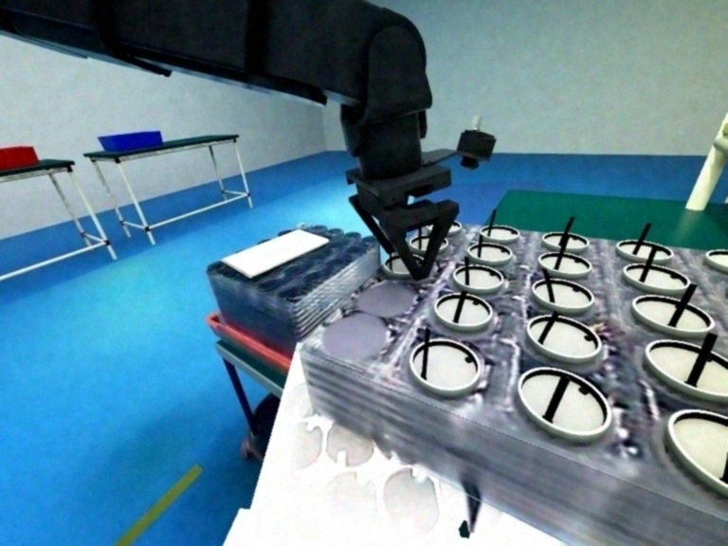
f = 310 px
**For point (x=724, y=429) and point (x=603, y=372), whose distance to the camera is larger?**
Looks like point (x=603, y=372).

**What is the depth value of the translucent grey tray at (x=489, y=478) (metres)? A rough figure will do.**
Roughly 0.20 meters.

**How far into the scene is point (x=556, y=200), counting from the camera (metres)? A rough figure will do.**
0.75 meters or so.

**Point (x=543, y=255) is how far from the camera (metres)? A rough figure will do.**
0.34 meters or so.

